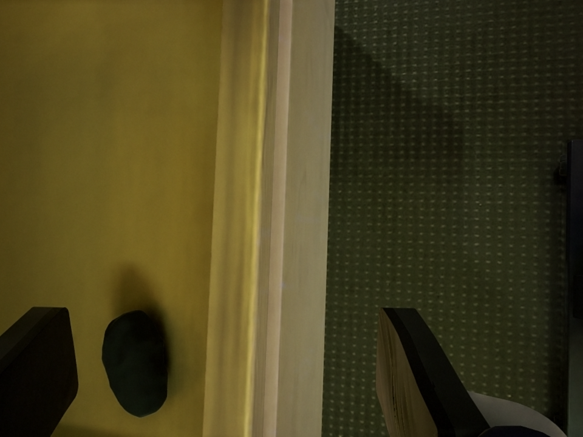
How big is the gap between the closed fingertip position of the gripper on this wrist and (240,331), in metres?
0.062

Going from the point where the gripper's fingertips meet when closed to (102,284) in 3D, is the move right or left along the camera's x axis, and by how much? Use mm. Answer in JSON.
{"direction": "left", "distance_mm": 150}

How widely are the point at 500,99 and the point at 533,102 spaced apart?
74mm

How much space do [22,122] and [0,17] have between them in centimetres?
11.1

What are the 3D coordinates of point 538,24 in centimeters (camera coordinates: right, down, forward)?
(59.1, -46.5, 108.9)

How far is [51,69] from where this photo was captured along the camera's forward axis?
40.7cm

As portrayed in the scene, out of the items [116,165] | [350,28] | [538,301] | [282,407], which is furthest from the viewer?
[350,28]

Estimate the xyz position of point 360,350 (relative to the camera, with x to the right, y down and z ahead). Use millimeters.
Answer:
(171, 329, 1113)

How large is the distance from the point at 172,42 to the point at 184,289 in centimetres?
21.4

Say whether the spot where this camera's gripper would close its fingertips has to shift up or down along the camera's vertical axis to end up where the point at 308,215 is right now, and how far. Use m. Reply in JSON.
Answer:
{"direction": "up", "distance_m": 0.029}

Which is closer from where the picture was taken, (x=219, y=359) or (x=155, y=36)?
(x=219, y=359)

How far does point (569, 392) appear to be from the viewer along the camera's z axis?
0.952 metres

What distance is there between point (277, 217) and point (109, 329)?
8.01 inches

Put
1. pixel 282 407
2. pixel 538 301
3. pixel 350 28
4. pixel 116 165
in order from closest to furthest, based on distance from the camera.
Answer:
1. pixel 282 407
2. pixel 116 165
3. pixel 538 301
4. pixel 350 28

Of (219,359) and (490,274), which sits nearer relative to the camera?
(219,359)

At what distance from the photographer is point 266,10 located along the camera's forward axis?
172 millimetres

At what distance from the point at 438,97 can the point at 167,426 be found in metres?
1.011

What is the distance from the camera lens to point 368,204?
1.135 m

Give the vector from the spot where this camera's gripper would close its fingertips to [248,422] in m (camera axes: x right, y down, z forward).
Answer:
(-0.001, 0.047, 0.058)

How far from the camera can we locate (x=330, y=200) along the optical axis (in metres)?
1.155

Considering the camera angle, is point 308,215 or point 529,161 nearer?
point 308,215

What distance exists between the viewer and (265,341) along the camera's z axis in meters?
0.179

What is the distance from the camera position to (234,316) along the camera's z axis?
0.540 feet

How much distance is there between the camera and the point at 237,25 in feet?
0.567

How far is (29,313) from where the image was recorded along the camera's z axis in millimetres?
87

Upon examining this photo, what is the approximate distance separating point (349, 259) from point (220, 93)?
3.247 ft

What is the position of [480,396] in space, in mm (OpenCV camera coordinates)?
(30, 28, 71)
